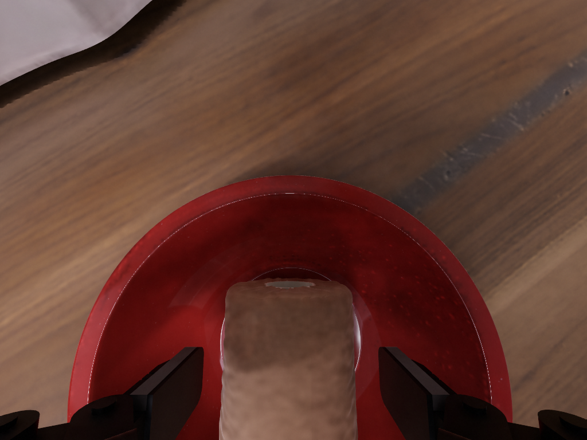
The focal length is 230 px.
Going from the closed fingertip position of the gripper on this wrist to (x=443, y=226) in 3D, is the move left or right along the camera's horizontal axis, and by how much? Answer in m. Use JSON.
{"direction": "right", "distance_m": 0.098}

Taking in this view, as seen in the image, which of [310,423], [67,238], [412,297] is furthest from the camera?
[67,238]

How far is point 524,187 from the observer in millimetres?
152

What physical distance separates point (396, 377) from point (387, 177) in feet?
0.370

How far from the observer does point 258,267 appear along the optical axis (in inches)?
5.53

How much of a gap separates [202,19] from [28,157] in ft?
0.507

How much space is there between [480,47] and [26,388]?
0.369 metres

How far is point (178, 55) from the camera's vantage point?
167 mm

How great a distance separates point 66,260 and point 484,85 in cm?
30.4

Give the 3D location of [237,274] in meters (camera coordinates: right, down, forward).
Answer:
(-0.033, 0.032, 0.138)

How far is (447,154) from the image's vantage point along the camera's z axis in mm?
155

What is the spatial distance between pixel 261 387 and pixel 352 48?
8.21 inches

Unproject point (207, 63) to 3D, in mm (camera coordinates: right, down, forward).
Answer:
(-62, -112, 166)

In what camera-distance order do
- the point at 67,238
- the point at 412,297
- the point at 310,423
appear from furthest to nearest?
the point at 67,238 > the point at 412,297 > the point at 310,423

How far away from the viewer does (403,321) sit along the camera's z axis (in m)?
0.123

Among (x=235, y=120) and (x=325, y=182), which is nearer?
(x=325, y=182)

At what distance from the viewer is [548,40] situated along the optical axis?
16.7 centimetres

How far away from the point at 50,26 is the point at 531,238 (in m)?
0.312

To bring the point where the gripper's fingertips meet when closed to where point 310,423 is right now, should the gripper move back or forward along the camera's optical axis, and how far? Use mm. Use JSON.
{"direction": "back", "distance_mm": 25}

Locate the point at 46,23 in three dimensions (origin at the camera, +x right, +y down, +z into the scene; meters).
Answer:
(-0.136, -0.108, 0.127)

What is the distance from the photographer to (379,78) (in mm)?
163

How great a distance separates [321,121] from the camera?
0.159 metres

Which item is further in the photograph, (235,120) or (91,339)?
(235,120)

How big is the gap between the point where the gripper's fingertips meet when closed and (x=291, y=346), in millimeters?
31

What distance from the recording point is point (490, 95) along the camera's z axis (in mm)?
161

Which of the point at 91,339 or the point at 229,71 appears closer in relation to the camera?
the point at 91,339

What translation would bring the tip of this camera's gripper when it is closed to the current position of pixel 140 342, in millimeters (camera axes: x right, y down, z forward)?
(-70, -9, 4)
